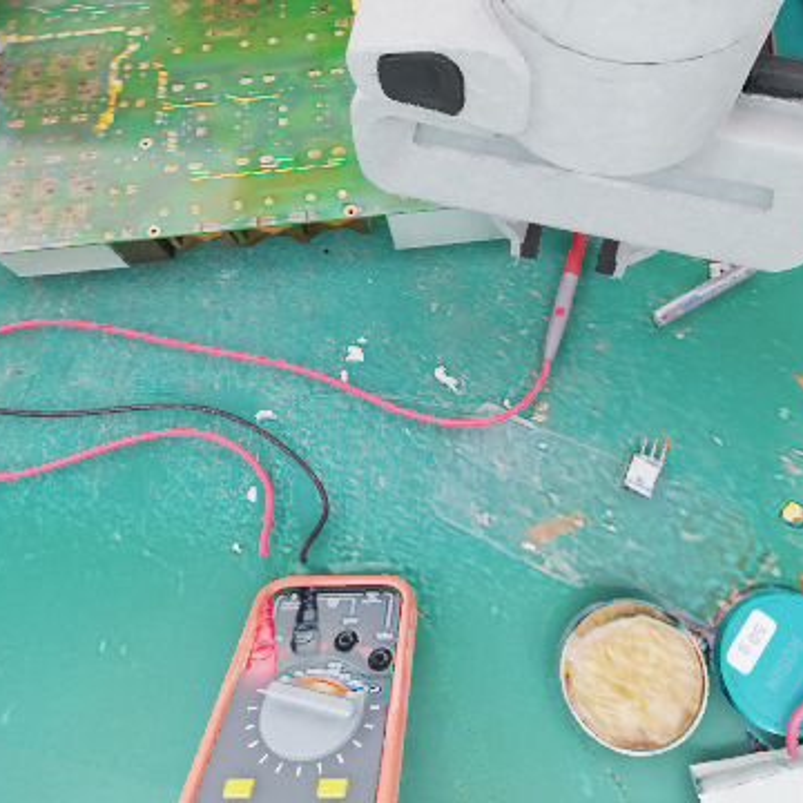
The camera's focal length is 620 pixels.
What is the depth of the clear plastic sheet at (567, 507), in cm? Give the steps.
Physical size ~ 15.9 cm
Edges: (450, 459), (738, 577)
Apparent size = sqrt((738 - 450)**2 + (577 - 459)**2) = 311 px
Depth = focal length * physical size / apparent size = 620 * 15.9 / 311 = 31.7 cm
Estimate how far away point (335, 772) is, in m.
0.228
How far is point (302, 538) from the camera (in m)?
0.328
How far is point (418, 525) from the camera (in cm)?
32.8
